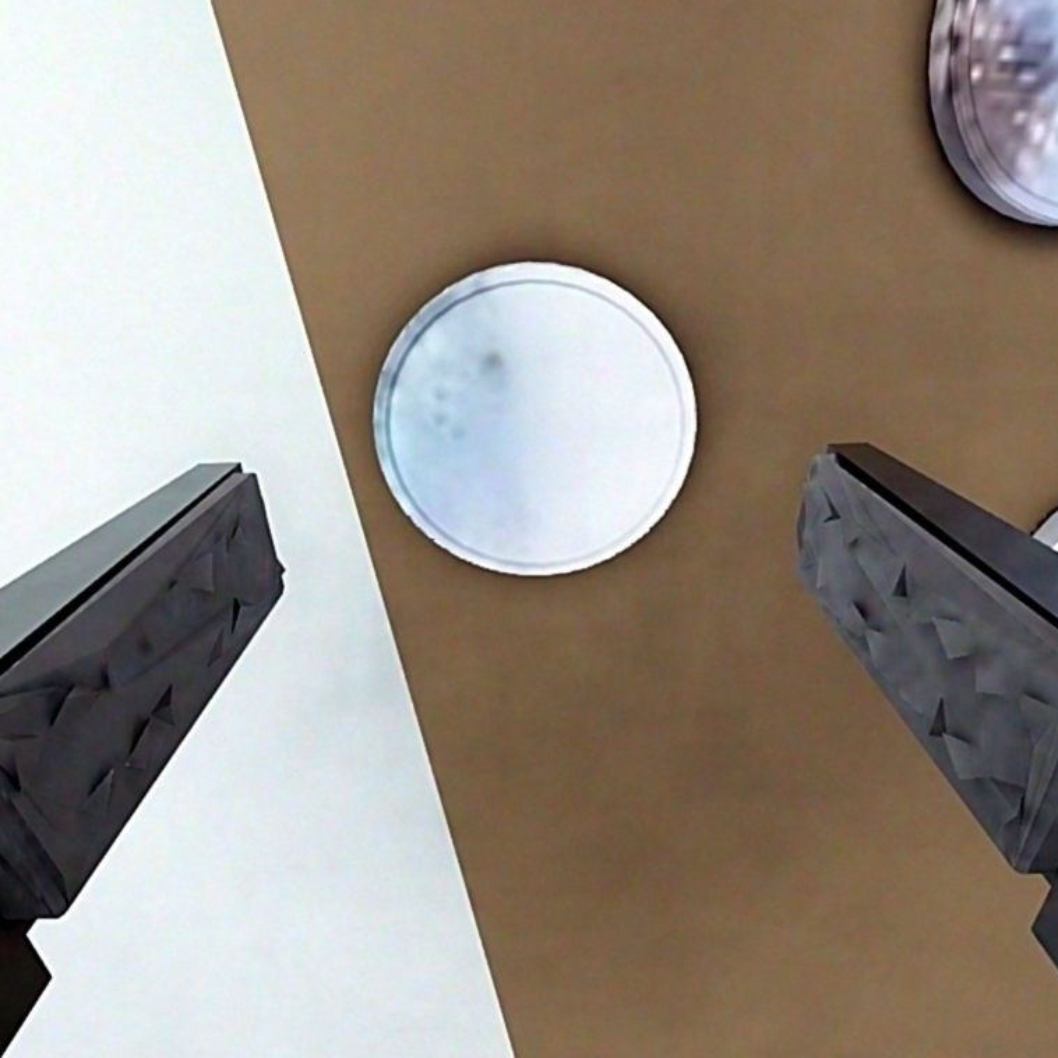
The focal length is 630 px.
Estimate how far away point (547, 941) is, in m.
0.165
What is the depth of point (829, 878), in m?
0.158
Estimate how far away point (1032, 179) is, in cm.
8.5
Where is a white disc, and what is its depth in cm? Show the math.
Location: (565, 427)
Opposite edges: (422, 308), (646, 531)
Size in the image = √((646 − 422)² + (531 − 308)²) = 316 px
Actual size ≈ 4.9 cm
Depth = focal length × actual size / size in the image = 630 × 4.9 / 316 = 9.8 cm
